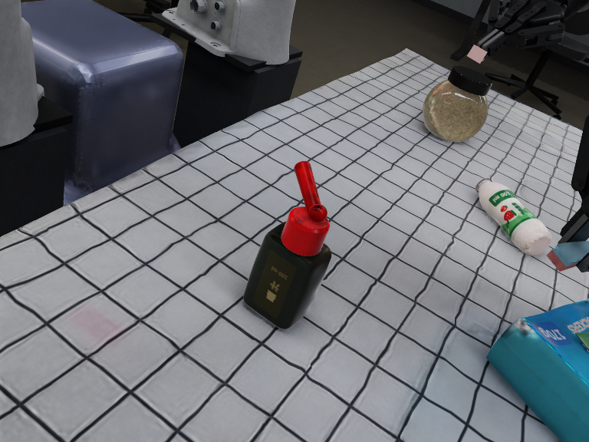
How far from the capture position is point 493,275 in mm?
553

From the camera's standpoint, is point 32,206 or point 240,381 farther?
point 32,206

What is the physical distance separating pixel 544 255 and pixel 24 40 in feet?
1.937

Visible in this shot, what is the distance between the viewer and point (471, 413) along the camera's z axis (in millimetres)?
397

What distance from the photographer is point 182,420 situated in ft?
1.069

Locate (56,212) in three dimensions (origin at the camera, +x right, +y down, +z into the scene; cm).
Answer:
(-19.7, -0.7, 44.2)

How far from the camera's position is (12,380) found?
0.314 m

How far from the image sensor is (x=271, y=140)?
25.80 inches

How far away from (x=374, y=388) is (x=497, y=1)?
0.632 m

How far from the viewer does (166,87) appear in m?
0.747

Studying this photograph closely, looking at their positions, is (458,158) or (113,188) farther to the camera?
(458,158)

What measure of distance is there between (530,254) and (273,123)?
0.348 meters

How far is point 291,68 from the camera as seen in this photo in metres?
0.922

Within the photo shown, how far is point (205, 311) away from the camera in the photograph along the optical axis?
0.404m

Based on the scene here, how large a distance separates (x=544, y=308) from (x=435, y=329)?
142 millimetres

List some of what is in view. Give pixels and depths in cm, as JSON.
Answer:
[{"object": "clear jar", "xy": [445, 122], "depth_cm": 79.3}, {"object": "black bottle", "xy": [287, 291], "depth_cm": 38.8}]

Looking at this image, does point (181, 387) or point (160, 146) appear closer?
point (181, 387)

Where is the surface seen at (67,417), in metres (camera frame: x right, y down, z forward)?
(-0.130, 0.113, 0.306)
